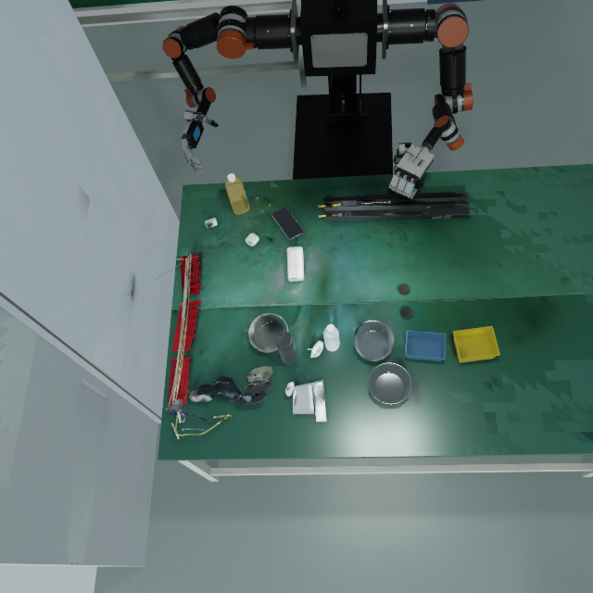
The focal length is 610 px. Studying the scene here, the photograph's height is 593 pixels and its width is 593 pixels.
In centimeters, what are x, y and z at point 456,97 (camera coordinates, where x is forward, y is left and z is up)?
(256.0, -67.3, 83.7)

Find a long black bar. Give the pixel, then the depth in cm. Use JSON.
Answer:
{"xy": [432, 199], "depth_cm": 257.0}

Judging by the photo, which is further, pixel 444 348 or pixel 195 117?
pixel 195 117

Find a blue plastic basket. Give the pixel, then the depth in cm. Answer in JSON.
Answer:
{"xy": [436, 346], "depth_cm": 230.2}

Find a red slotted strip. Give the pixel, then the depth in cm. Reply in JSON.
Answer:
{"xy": [190, 321], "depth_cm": 240.7}

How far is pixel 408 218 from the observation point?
99.76 inches

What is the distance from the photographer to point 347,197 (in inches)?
101.88

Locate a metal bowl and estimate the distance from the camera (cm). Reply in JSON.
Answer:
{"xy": [389, 375], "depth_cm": 227.4}

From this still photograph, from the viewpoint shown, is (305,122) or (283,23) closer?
(283,23)

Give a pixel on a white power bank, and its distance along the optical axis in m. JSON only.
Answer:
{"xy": [292, 257], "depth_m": 2.494}

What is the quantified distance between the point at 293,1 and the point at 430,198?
0.985 meters

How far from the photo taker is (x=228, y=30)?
98.21 inches

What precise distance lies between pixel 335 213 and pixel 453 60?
768mm

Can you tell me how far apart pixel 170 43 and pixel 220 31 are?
28.1 cm

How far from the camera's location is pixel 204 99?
2752 mm

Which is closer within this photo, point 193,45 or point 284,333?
point 284,333

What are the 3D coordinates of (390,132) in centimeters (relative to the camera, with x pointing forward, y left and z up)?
(321.0, -49.7, 86.4)

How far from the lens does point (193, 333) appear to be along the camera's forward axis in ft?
7.904

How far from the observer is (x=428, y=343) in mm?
2311

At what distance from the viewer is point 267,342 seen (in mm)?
2370

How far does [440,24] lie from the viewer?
2393mm

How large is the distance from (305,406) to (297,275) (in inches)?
21.27
